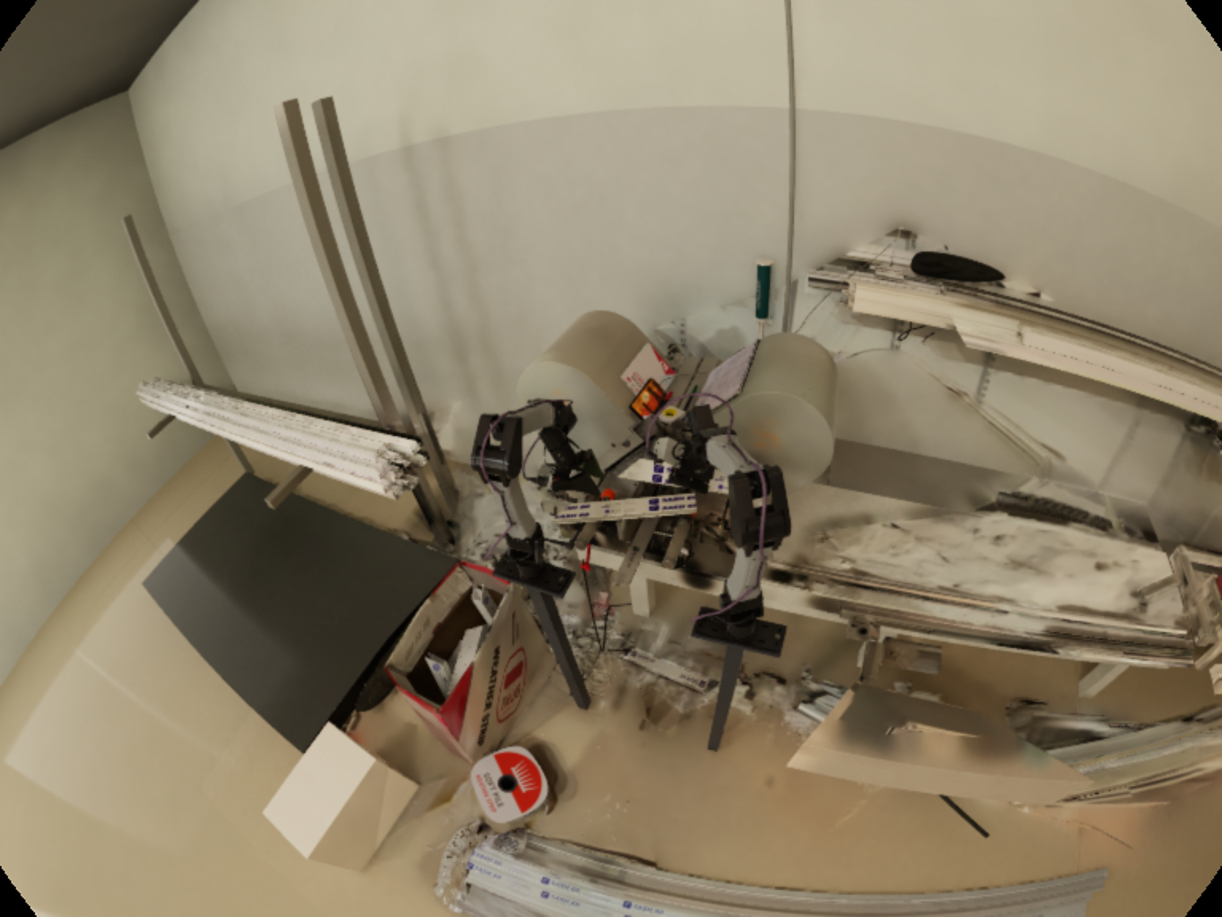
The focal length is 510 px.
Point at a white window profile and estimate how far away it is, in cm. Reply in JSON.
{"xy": [640, 508], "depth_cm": 133.6}
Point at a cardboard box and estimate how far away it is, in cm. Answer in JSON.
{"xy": [342, 790], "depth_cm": 128.9}
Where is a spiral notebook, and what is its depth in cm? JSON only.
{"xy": [731, 382], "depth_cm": 134.5}
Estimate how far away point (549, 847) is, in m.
1.417
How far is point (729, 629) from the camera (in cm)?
105.5
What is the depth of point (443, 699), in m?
1.862
